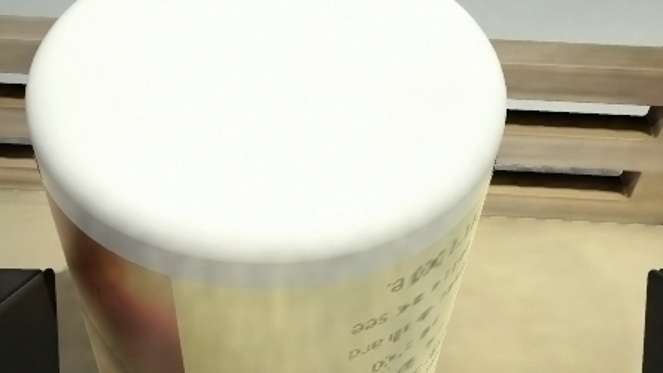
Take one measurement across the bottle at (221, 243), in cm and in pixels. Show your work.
Actual size ≈ 4.9 cm
Edge pixels: (73, 286), (494, 164)
Apparent size = √((494 - 73)² + (286 - 164)²) = 438 px
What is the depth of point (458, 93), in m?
0.083
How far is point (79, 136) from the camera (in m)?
0.077
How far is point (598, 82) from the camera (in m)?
0.166
